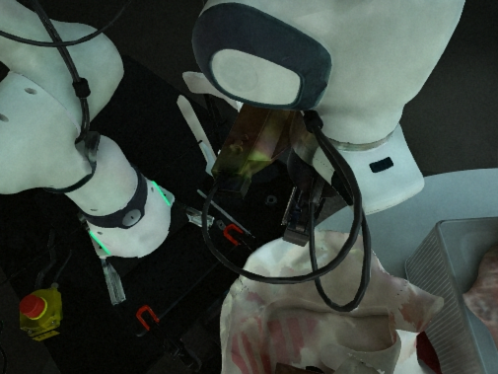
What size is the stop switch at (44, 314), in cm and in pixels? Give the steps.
Actual span ≈ 9.4 cm
Opposite edges: (36, 290), (53, 336)
Apparent span = sqrt((53 - 36)^2 + (336 - 290)^2) = 49 px
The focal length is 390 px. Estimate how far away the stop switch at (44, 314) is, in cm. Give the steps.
Depth = focal length * actual span / apparent span = 390 * 9.4 / 49 = 74.8 cm
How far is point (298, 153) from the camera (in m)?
0.367
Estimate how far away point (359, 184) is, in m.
0.321
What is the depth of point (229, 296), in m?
0.577
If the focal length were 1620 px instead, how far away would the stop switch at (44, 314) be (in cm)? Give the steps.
Depth = focal length * actual span / apparent span = 1620 * 9.4 / 49 = 310.8 cm
